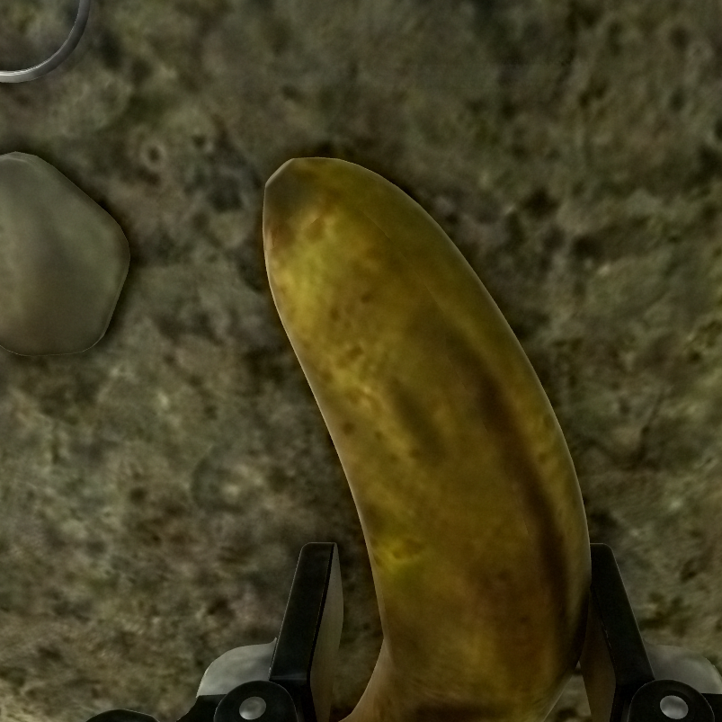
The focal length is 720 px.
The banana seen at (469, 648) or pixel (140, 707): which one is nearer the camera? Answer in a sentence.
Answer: Of the two, the banana seen at (469, 648) and pixel (140, 707), the one nearest the camera is the banana seen at (469, 648).
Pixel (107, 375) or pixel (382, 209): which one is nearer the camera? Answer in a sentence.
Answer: Of the two, pixel (107, 375) and pixel (382, 209), the one nearest the camera is pixel (382, 209).
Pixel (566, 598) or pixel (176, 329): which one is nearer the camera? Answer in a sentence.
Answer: Of the two, pixel (566, 598) and pixel (176, 329), the one nearest the camera is pixel (566, 598).
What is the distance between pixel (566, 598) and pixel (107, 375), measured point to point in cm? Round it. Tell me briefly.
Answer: The straight-line distance between pixel (566, 598) and pixel (107, 375) is 10cm.
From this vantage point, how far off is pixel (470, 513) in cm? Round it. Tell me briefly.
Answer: Pixel (470, 513) lies at roughly 11cm from the camera.
